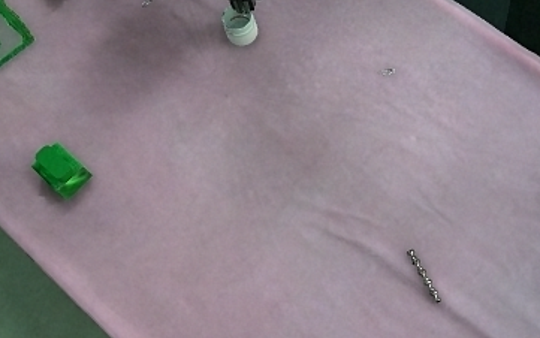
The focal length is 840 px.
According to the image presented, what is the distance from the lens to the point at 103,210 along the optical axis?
125.0 centimetres

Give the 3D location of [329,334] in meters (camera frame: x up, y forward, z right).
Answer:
(-0.222, 1.129, 0.080)

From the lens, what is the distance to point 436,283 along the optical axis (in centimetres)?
113.3

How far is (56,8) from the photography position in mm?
1403

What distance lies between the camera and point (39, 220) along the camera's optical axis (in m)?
1.26

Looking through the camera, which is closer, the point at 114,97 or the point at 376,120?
the point at 376,120

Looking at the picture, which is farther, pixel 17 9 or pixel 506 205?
pixel 17 9

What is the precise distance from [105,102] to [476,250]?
0.61m

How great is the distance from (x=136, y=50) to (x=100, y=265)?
35.5 cm

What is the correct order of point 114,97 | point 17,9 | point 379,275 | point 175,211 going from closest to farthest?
point 379,275, point 175,211, point 114,97, point 17,9

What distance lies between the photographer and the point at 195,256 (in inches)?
47.27

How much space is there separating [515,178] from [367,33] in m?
0.32

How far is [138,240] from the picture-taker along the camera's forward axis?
4.015ft

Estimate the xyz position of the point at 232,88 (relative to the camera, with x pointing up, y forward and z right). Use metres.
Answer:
(0.123, 1.294, -0.057)

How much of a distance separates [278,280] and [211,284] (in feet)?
0.31

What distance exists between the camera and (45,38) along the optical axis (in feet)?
4.54

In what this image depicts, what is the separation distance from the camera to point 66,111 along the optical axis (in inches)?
52.14

